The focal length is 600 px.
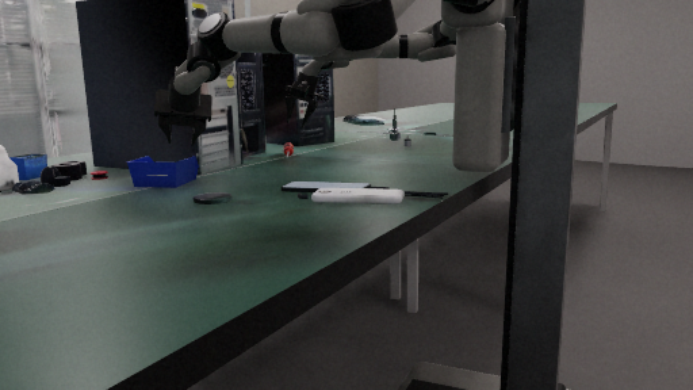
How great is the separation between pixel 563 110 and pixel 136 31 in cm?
95.9

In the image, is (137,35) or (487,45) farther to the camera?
(137,35)

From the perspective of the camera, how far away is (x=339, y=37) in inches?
34.67

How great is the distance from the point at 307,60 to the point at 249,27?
93.9 centimetres

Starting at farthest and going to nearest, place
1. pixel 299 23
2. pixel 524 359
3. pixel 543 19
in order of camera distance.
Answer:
pixel 524 359 > pixel 543 19 > pixel 299 23

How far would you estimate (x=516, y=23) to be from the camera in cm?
113.5

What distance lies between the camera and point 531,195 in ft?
3.880

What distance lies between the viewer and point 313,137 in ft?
6.338

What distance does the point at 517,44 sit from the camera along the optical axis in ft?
3.844

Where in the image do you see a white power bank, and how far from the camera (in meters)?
(390, 195), 1.040 meters

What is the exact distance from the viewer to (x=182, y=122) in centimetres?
111.2

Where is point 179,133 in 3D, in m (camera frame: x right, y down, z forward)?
(-0.387, -0.143, 1.383)

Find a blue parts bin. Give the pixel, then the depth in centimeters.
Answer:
(138,167), 122.9 centimeters

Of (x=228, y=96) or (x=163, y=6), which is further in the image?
(x=228, y=96)

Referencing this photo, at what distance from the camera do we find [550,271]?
1.197 m

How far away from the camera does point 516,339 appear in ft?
4.106

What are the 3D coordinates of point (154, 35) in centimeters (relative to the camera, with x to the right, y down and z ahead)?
(-43.6, -36.2, 135.9)

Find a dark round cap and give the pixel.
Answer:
(217,197)

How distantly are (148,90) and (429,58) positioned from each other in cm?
72.8

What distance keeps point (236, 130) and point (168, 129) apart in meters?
0.386
